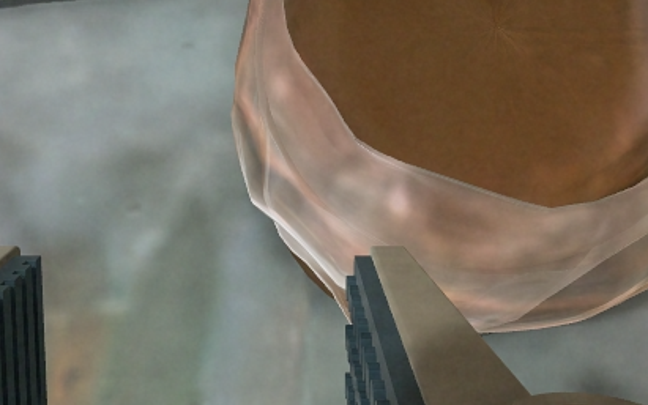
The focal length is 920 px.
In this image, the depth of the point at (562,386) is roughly 28.4 centimetres.
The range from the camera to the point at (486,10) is 19.9 centimetres.
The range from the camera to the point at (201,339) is 28.3 centimetres.
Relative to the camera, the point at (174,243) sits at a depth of 29.1 centimetres.
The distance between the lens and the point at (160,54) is 30.7 centimetres.
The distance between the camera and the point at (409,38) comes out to 19.8 centimetres.
